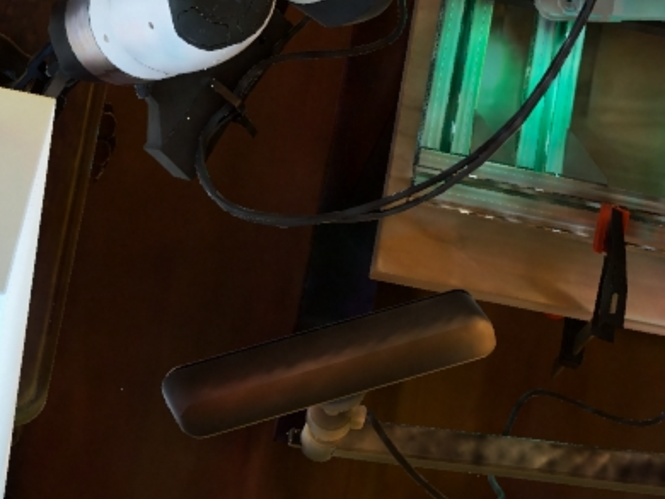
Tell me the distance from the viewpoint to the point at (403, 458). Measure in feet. 5
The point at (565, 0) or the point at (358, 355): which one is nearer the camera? point at (358, 355)
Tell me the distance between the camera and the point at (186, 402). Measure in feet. 5
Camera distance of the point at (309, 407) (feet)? 5
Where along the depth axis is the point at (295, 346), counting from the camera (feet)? 5
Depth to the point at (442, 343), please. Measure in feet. 5
